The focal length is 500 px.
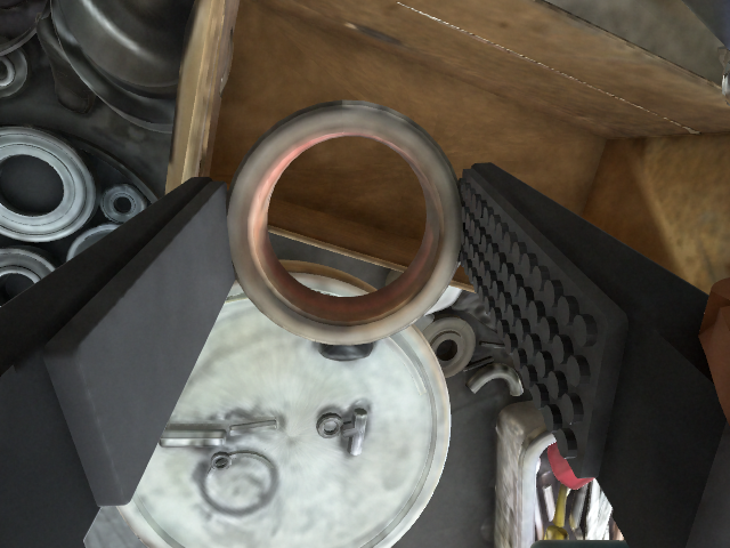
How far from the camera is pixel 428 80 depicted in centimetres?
24.1

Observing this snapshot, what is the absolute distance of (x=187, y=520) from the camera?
0.160 meters

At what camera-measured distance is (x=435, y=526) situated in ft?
1.077

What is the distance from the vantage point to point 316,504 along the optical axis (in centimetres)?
16.8

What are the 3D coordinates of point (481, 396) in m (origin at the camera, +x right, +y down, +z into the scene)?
(0.072, 0.075, 0.306)

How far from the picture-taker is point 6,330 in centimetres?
4.6

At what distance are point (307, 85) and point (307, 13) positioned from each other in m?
0.030

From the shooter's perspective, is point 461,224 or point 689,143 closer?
point 461,224

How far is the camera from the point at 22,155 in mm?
211

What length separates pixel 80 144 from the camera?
211mm

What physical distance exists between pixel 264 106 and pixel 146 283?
0.186m

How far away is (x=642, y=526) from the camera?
4.5 centimetres

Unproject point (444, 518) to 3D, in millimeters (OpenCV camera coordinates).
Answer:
(52, 160, 328)

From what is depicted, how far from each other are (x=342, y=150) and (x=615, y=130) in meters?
0.137

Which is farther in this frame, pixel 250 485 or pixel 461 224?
pixel 250 485

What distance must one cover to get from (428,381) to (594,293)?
12.2 cm

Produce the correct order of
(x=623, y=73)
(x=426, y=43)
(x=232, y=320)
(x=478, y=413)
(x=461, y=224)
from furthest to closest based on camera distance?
(x=478, y=413) > (x=426, y=43) > (x=623, y=73) > (x=232, y=320) > (x=461, y=224)
